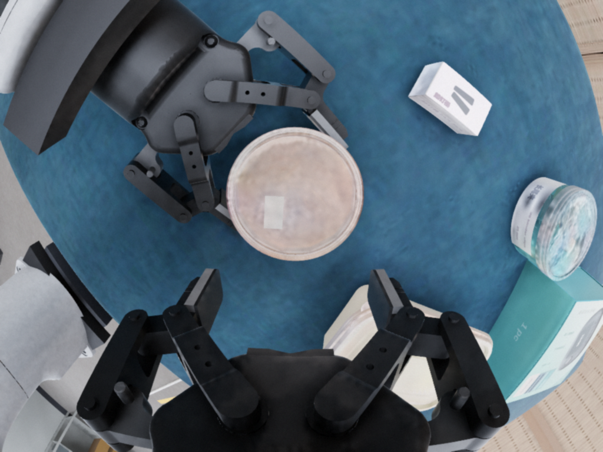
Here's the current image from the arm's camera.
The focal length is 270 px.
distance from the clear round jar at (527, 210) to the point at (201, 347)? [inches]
About 12 inches, straight-line.
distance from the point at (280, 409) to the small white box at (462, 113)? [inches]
About 9 inches, straight-line.
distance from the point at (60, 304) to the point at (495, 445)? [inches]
About 54 inches, straight-line.
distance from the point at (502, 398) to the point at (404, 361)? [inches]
About 2 inches, straight-line.
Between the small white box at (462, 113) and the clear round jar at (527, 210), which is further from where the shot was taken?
It would be the clear round jar.
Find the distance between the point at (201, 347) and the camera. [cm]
Roughly 8 centimetres from the viewpoint.
